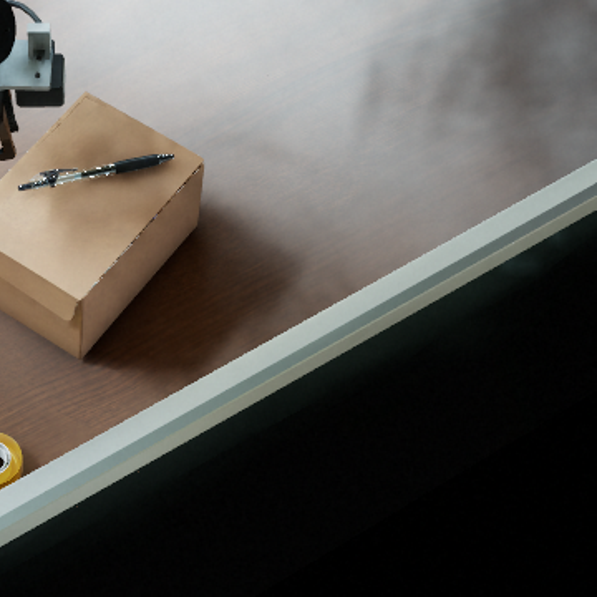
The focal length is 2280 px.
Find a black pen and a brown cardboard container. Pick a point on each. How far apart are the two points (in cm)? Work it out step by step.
Black pen: pixel (105, 169), depth ≈ 207.2 cm
Brown cardboard container: pixel (62, 261), depth ≈ 202.0 cm
Gap across the image ≈ 8.9 cm
Depth gap = 207.2 - 202.0 = 5.2 cm
Straight-line distance = sqrt(gap across the image^2 + depth gap^2) = sqrt(8.9^2 + 5.2^2) = 10.3 cm
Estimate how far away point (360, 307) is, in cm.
167.9
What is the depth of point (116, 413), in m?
2.043
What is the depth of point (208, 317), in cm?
210.7
